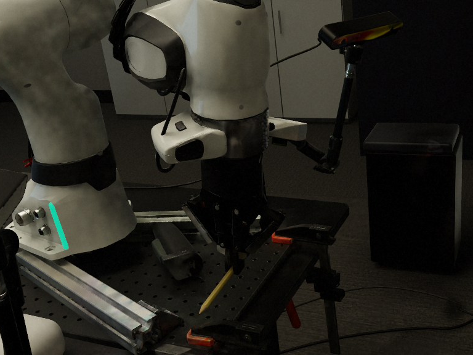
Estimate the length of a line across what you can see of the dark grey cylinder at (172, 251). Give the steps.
Physical size ≈ 5.4 cm
Edges: (160, 262), (187, 239)
Size in pixels = √((187 - 160)² + (262 - 239)²) = 35 px
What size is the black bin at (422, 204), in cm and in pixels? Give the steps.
Physical size ≈ 52.4 cm
Edges: (410, 265), (413, 123)
Size in pixels = √((413 - 410)² + (265 - 123)²) = 142 px
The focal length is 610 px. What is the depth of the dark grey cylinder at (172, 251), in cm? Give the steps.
Distance = focal length × physical size / size in pixels = 610 × 5.4 / 35 = 94.1 cm
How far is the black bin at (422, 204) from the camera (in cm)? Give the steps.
Distance = focal length × physical size / size in pixels = 610 × 52.4 / 142 = 225.1 cm
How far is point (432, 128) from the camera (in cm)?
218.9
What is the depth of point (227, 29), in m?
0.606
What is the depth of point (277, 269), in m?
0.944
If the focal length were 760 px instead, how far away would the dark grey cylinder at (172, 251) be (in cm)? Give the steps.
Distance = focal length × physical size / size in pixels = 760 × 5.4 / 35 = 117.3 cm
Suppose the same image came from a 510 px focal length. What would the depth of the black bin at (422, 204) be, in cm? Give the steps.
Distance = focal length × physical size / size in pixels = 510 × 52.4 / 142 = 188.2 cm
